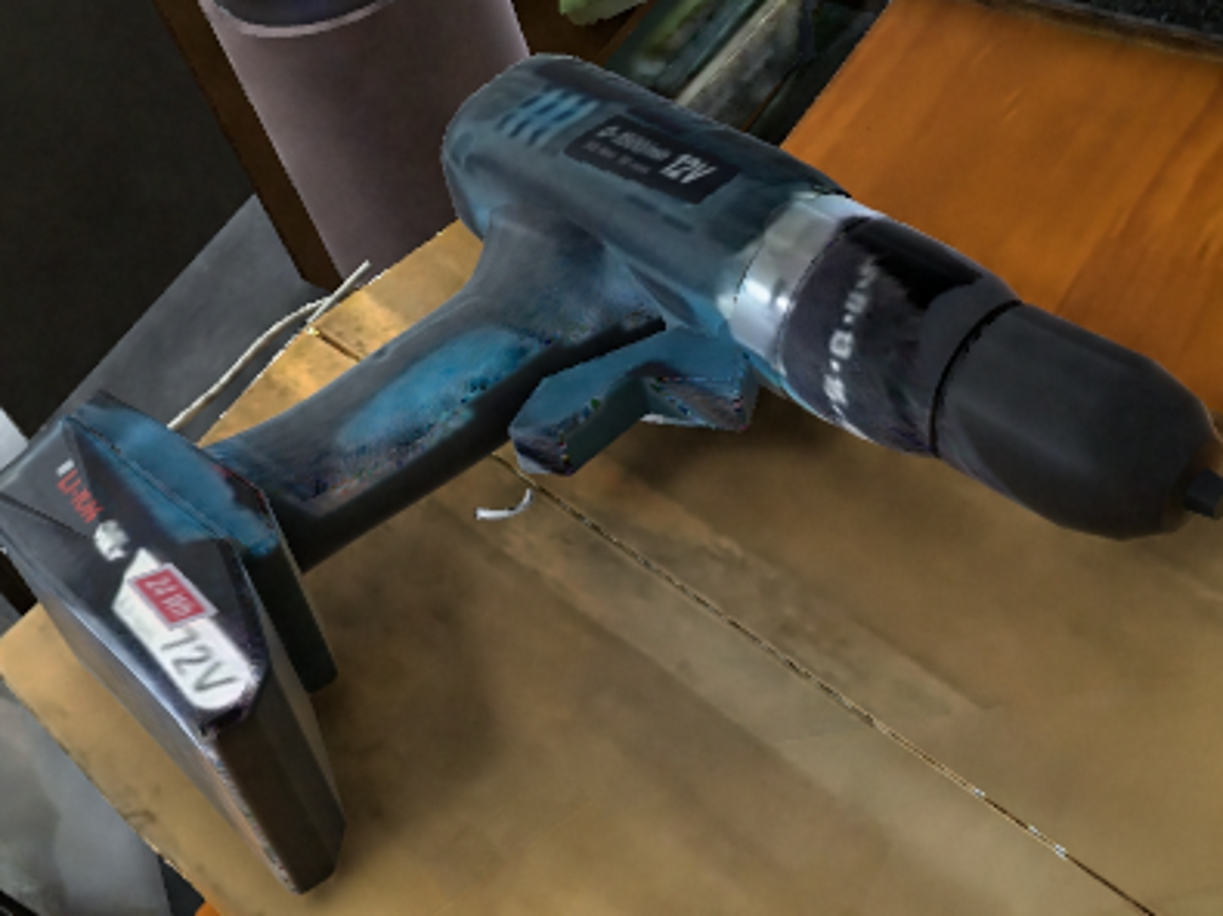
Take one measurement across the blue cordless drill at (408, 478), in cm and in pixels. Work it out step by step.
True size ≈ 22.0 cm
Endpoints: (53, 624), (959, 252)
Size in pixels = √((959 − 53)² + (624 − 252)²) = 979 px
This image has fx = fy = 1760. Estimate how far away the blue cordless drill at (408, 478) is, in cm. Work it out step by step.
Distance from the camera = focal length × true size ÷ size in pixels = 1760 × 22.0 ÷ 979 = 39.6 cm
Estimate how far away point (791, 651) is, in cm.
41.1
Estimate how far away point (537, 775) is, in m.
0.41
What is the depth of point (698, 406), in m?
0.42
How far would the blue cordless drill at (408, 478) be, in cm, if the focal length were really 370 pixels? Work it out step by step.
Distance from the camera = focal length × true size ÷ size in pixels = 370 × 22.0 ÷ 979 = 8.3 cm
